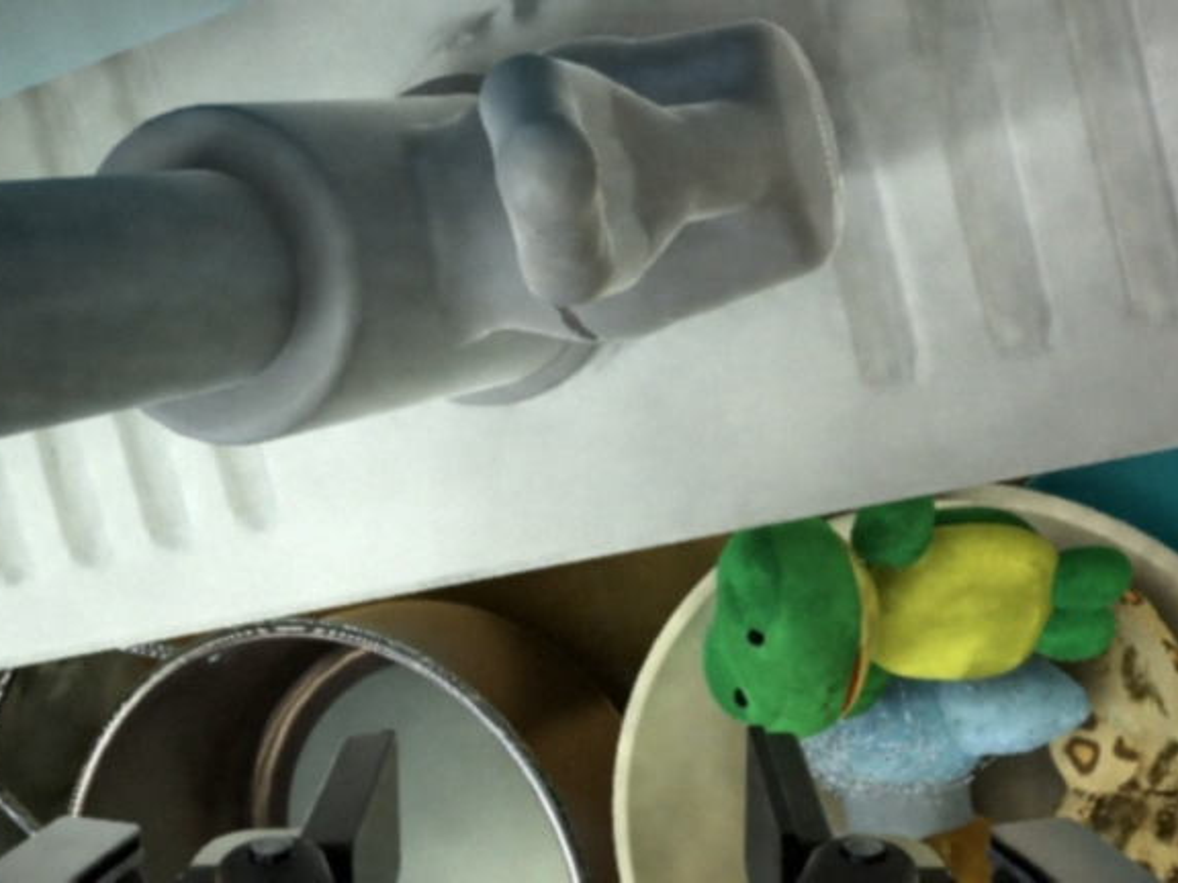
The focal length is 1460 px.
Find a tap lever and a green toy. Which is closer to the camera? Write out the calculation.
Tap lever: pixel (710, 191), depth ≈ 13.5 cm
Green toy: pixel (774, 663), depth ≈ 23.5 cm
Comparison: 13.5 < 23.5
Answer: tap lever
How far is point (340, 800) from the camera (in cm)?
18.2
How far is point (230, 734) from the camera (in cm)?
35.5
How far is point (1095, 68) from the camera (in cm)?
19.3
